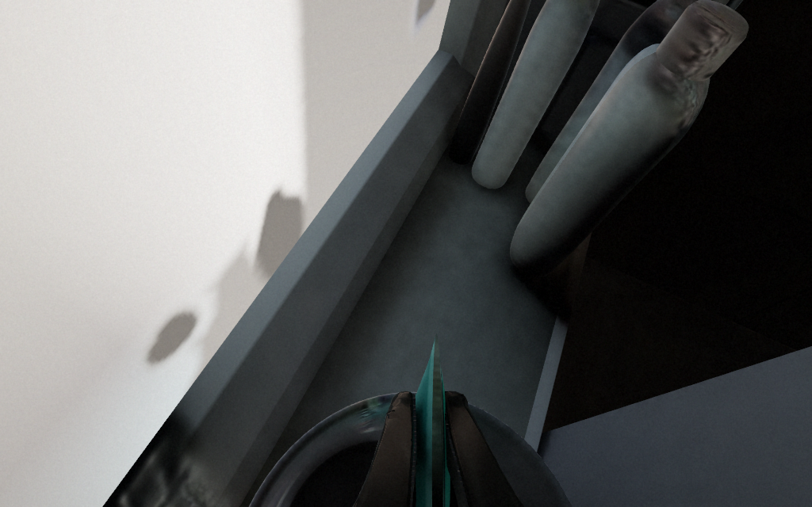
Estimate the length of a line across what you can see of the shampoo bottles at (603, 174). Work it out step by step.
Actual size ≈ 20.0 cm
Endpoints: (534, 276), (721, 3)
Size in the image = √((721 − 534)² + (276 − 3)²) = 331 px
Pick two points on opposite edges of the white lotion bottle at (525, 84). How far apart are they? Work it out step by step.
Actual size ≈ 3.5 cm
Endpoints: (510, 77), (552, 98)
Size in the image = √((552 − 510)² + (98 − 77)²) = 47 px
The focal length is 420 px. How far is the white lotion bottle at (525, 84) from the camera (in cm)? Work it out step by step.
Distance = focal length × actual size ÷ size in the image = 420 × 3.5 ÷ 47 = 31.3 cm
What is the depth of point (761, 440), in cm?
14.0
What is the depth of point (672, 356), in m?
0.993
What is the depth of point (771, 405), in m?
0.143
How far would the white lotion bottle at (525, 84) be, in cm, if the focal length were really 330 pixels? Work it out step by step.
Distance = focal length × actual size ÷ size in the image = 330 × 3.5 ÷ 47 = 24.6 cm
